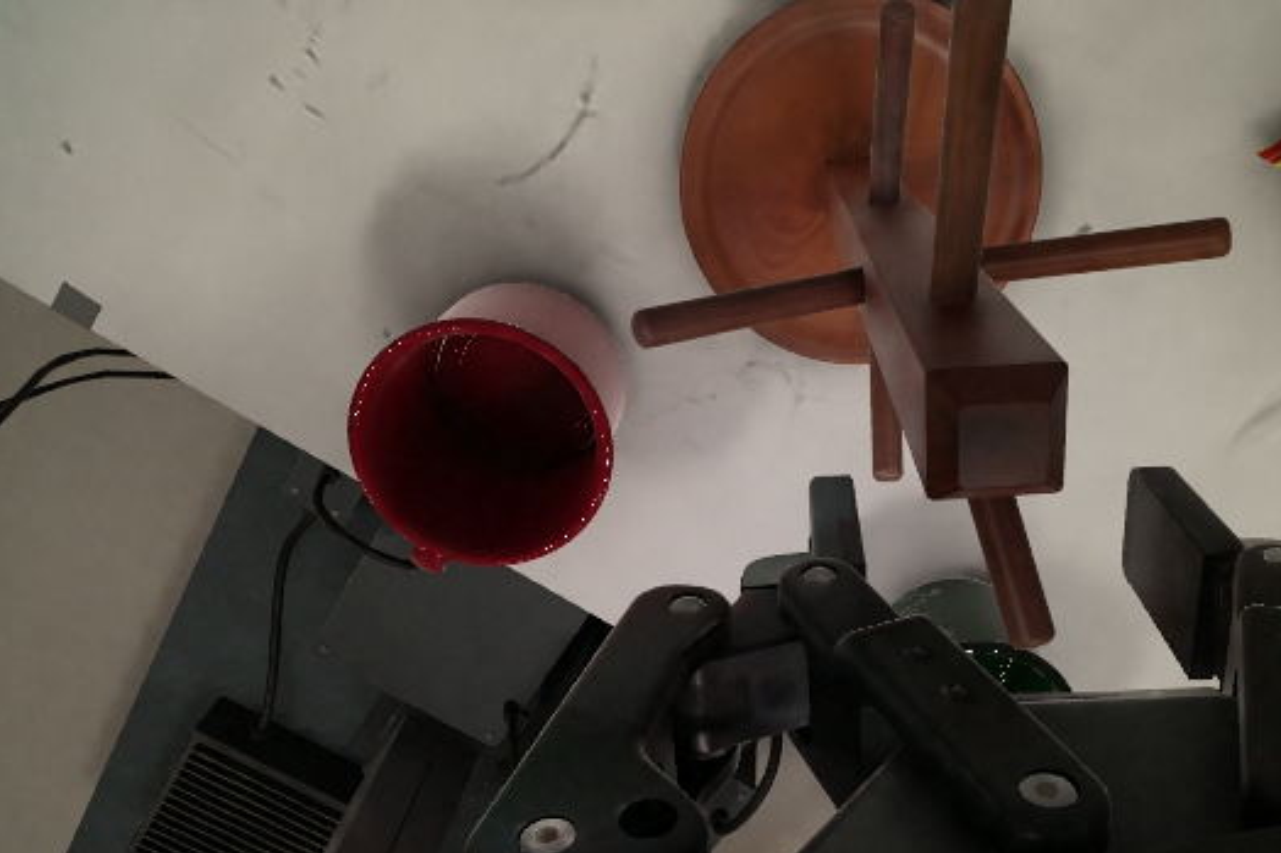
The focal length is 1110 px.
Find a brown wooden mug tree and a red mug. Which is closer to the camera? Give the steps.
Brown wooden mug tree: pixel (915, 111), depth ≈ 44.2 cm
Red mug: pixel (499, 414), depth ≈ 50.6 cm
Depths: 44.2 < 50.6
Closer: brown wooden mug tree
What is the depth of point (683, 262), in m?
0.483
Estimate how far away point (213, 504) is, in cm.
112.8
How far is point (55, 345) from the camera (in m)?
1.064
